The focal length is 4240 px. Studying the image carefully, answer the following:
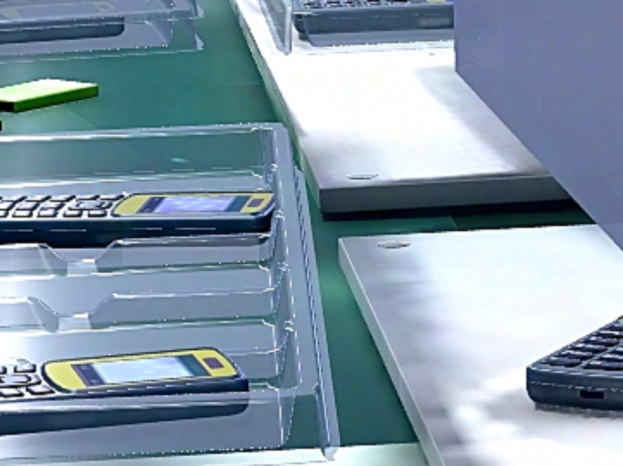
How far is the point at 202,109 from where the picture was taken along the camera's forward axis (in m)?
1.884

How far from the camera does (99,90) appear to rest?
1.948m

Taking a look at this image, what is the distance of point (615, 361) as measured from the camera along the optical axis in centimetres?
125.3

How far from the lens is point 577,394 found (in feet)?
4.079

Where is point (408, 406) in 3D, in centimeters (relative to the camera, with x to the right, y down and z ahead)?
(2.9, 5.3, 128.7)

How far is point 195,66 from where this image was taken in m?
2.007

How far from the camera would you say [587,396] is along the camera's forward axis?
124.2 cm

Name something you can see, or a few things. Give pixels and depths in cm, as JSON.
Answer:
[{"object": "phone", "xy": [599, 368], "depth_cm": 124.5}, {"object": "white work board", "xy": [392, 147], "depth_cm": 169.4}]

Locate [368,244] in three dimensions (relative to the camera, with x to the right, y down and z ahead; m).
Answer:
(0.020, 0.004, 1.505)

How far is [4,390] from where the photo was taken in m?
1.293

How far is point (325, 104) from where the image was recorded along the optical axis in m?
1.804
